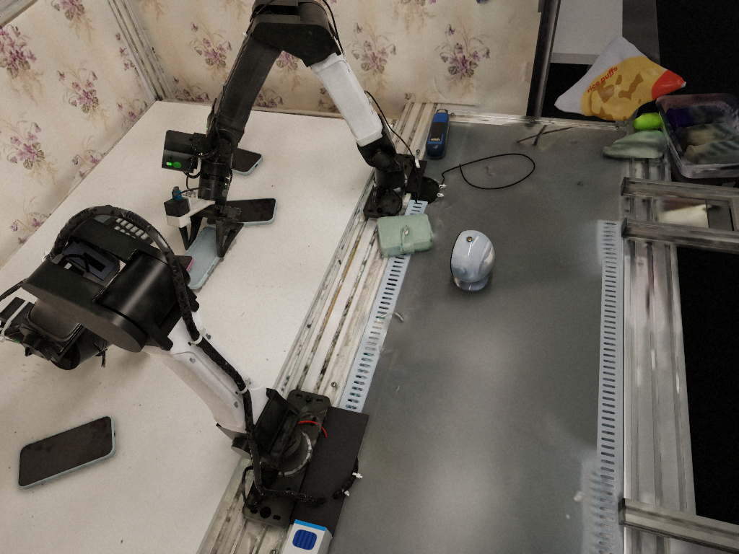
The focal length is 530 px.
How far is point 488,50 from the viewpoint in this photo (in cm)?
119.2

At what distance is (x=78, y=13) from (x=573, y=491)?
143.7 centimetres

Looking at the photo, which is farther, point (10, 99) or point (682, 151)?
point (10, 99)

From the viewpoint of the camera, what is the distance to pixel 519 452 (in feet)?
2.540

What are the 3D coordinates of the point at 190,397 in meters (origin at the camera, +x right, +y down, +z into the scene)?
(-0.299, 0.202, 0.886)

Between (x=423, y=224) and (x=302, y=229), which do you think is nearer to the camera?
(x=423, y=224)

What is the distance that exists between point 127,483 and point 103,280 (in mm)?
411

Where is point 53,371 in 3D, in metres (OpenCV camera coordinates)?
(-0.567, 0.169, 0.948)

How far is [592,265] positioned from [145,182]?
1.003 m

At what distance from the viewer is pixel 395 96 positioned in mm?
1351

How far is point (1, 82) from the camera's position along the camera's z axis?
1.116 metres

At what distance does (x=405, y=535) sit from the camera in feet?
2.366

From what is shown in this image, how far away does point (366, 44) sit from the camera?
49.82 inches

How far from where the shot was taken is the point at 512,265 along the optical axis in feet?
3.247

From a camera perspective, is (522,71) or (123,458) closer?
(123,458)

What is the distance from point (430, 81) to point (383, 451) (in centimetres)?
89.9

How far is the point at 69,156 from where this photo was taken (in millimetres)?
1291
